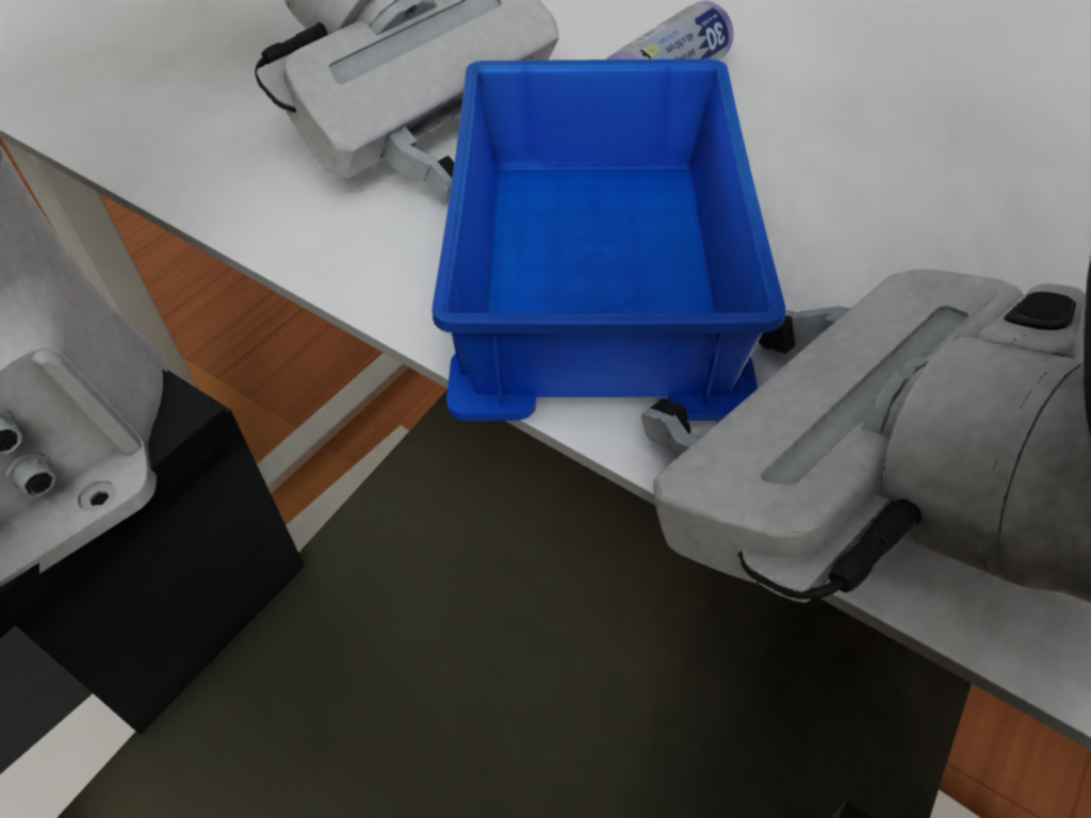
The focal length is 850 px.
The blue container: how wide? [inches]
Approx. 6.4 inches.
